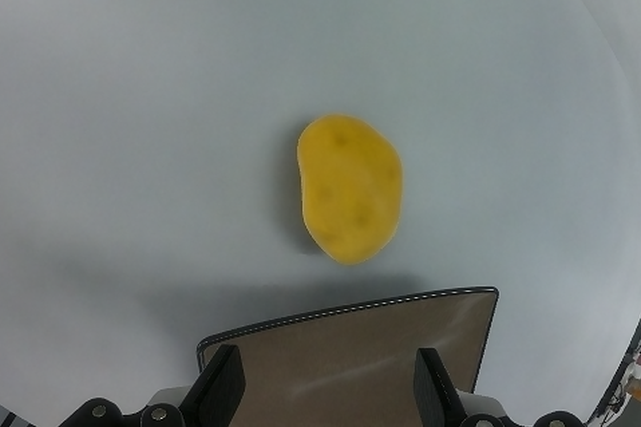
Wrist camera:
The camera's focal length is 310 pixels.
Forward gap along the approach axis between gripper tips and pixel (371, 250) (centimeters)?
approximately 7.8 cm
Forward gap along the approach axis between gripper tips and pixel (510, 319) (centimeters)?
approximately 19.6 cm
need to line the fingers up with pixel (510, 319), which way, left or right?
right
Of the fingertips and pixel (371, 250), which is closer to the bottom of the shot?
the fingertips
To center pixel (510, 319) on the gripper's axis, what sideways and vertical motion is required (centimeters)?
19.9 cm to the right and 9.9 cm down
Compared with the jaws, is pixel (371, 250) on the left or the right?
right
